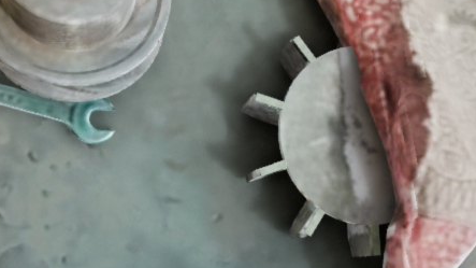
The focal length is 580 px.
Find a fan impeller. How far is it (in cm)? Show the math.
Position in the image: (314, 109)
Opposite edges: (252, 171), (377, 133)
Span in the image = sqrt((377 - 252)^2 + (171 - 133)^2) = 131 px
Real span: about 6.7 cm
Distance = focal length * real span / span in the image = 580 * 6.7 / 131 = 29.7 cm
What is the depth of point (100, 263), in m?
0.28
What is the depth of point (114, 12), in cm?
22.8
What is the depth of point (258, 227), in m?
0.30
